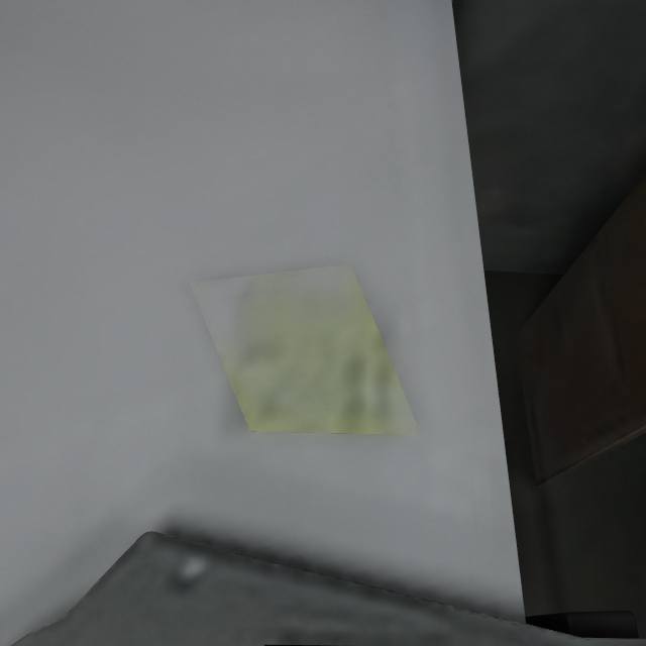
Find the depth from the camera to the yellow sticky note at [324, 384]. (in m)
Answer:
0.257 m
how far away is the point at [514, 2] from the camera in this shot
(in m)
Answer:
0.689 m
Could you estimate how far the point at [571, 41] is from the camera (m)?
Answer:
0.733 m
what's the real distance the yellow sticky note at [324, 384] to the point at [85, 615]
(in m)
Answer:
0.124 m
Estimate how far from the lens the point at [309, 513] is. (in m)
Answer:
0.233 m
